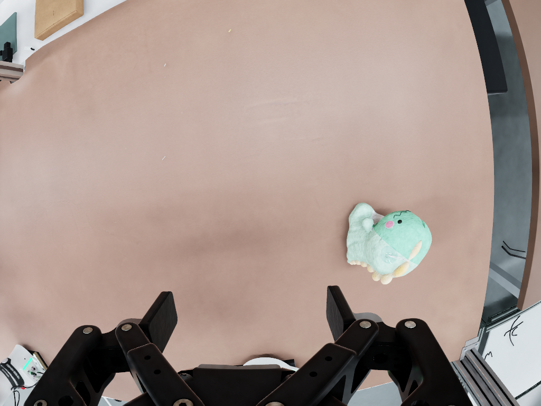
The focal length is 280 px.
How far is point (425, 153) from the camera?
1.810ft

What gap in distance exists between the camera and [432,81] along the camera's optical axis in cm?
51.3

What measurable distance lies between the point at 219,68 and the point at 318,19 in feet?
0.772

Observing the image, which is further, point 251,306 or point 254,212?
point 251,306

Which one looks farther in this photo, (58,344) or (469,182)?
(58,344)

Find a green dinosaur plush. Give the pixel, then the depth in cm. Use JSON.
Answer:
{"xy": [386, 249], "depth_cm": 42.4}

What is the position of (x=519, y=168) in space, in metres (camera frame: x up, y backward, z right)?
(0.216, -1.262, 1.573)

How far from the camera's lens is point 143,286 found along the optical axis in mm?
644

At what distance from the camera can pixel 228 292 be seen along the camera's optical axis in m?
0.638

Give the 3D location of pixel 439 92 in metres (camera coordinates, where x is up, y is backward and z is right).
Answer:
(0.250, -0.518, 0.384)

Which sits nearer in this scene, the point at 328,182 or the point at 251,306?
the point at 328,182

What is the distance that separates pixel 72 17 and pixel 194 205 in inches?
23.66

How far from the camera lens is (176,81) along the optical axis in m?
0.531

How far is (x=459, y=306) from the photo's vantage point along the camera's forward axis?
2.109 ft

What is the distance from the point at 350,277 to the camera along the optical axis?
2.042 ft

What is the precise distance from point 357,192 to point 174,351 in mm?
657

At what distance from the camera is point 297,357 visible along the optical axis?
683 millimetres

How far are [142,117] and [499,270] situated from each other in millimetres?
1328
